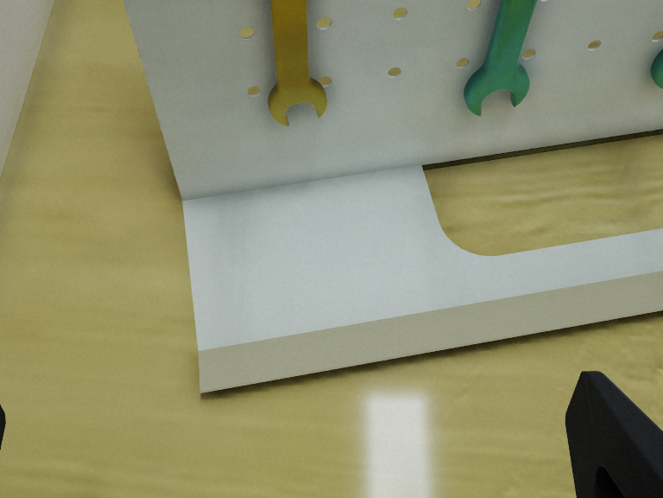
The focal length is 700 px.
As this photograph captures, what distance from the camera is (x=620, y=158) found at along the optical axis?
1.015ft

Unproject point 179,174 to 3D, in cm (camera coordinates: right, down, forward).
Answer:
(-6.1, -3.0, 28.0)

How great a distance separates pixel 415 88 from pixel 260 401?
131 mm

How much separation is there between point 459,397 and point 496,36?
13.0 cm

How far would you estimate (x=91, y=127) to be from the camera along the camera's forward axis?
12.34 inches

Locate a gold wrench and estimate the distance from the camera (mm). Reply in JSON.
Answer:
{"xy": [292, 22], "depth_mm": 221}

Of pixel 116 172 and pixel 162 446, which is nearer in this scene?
pixel 162 446

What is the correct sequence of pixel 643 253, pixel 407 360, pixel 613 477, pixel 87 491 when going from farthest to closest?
pixel 643 253
pixel 407 360
pixel 87 491
pixel 613 477

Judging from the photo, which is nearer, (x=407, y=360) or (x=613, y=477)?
(x=613, y=477)

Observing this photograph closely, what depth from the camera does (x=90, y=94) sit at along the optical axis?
0.322 meters

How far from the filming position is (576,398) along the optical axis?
0.118 m

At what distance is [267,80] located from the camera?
24.8cm

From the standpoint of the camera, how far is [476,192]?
300mm

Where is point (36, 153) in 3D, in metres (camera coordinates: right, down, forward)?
(-0.129, -0.042, 0.306)

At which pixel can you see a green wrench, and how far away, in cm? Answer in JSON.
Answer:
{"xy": [513, 24], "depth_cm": 23.8}

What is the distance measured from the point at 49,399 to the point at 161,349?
4.3 cm

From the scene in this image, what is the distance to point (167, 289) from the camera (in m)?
0.276

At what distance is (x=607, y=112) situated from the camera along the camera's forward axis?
0.299 metres

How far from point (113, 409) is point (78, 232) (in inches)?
3.07
